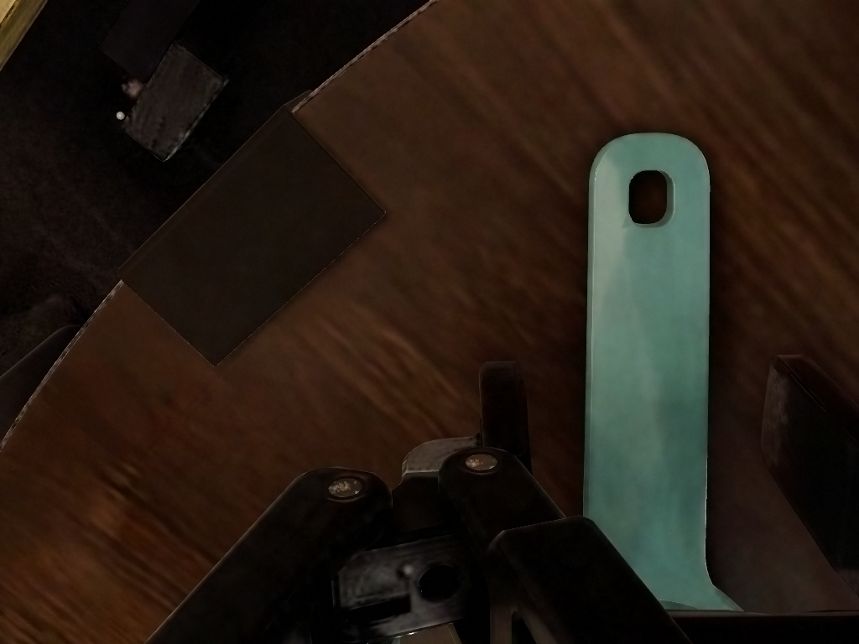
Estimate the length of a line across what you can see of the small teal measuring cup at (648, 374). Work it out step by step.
True span ≈ 2.2 cm
Opposite edges: (585, 380), (708, 370)
Span in the image = √((708 − 585)² + (380 − 370)²) = 123 px
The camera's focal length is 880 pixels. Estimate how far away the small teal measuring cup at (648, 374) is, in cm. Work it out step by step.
Depth = focal length × true span / span in the image = 880 × 2.2 / 123 = 15.7 cm
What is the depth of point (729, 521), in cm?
19.2
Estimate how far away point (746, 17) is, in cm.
15.5
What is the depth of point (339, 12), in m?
1.184
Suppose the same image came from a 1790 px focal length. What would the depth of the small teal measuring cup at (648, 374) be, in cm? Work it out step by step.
Depth = focal length × true span / span in the image = 1790 × 2.2 / 123 = 32.0 cm
